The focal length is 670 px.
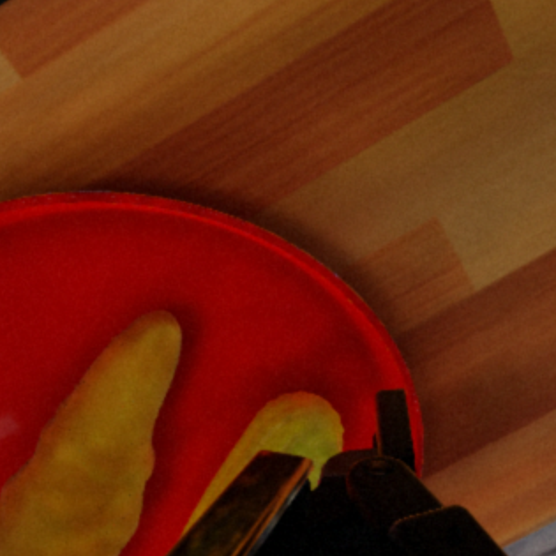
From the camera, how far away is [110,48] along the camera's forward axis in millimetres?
184

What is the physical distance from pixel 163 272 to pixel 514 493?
0.156m

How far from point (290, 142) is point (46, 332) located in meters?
0.092

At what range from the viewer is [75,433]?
0.647 feet

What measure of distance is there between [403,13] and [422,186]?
48mm

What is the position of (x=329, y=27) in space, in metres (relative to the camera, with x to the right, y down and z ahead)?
(0.015, -0.067, 0.181)

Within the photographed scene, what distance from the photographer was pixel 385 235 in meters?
0.204

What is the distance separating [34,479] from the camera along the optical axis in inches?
7.85

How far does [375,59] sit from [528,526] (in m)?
0.190

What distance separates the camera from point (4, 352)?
0.704 ft

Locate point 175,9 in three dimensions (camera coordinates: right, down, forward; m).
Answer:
(-0.025, -0.068, 0.180)

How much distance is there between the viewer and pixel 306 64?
18.5 cm

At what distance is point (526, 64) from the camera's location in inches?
7.22

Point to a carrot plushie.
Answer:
(53, 525)

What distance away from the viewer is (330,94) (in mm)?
188
